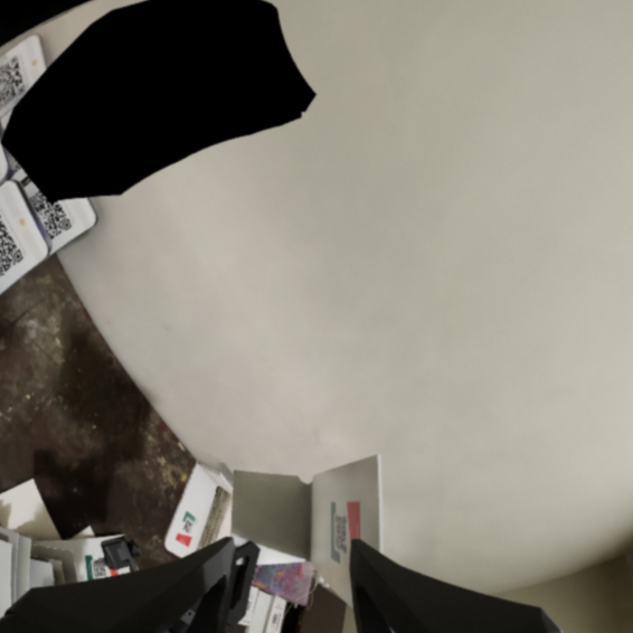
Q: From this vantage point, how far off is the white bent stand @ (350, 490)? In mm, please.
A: 187
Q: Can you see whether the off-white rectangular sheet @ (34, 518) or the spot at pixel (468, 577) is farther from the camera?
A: spot at pixel (468, 577)
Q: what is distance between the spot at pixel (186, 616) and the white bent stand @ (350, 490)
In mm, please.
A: 174
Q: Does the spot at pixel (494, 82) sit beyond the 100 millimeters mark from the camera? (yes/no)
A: yes
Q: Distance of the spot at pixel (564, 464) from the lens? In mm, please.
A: 500
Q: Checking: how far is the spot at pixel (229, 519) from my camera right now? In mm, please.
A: 612
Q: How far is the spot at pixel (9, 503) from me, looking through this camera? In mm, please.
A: 219
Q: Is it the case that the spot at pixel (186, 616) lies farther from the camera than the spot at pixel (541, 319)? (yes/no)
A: no
